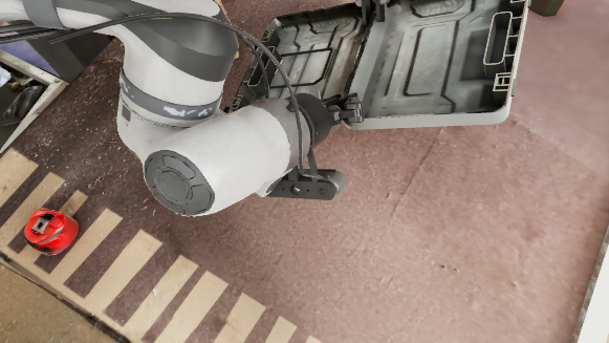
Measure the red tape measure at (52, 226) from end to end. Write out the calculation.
Actual span ≈ 7.5 cm
Edge pixels: (39, 252), (60, 212)
Span in pixels = √((60 - 39)² + (252 - 212)²) = 45 px
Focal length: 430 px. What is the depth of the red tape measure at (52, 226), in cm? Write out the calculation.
Depth = focal length × actual span / span in pixels = 430 × 7.5 / 45 = 71.7 cm
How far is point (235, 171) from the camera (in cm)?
40.6
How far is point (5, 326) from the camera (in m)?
0.73
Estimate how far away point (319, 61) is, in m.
0.78
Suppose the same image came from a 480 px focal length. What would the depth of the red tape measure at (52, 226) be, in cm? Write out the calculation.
Depth = focal length × actual span / span in pixels = 480 × 7.5 / 45 = 80.0 cm
